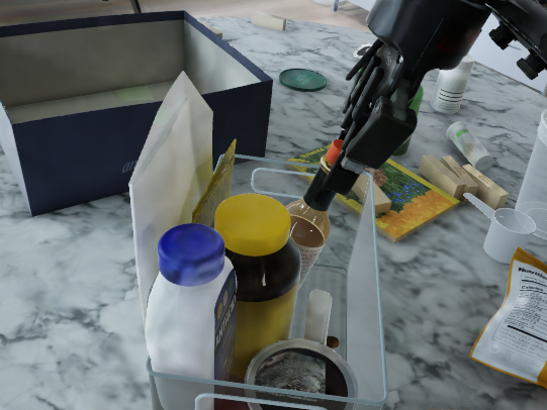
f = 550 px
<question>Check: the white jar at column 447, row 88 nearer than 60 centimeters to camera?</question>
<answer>No.</answer>
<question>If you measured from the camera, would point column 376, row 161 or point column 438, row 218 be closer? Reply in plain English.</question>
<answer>Looks like point column 376, row 161.</answer>
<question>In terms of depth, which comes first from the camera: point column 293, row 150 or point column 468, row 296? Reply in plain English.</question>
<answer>Pretty sure it's point column 468, row 296.</answer>
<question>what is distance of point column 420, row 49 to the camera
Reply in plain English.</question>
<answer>Its depth is about 36.1 centimeters.</answer>
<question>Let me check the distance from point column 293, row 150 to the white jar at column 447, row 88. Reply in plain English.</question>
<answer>Straight line: 30.3 centimeters.</answer>
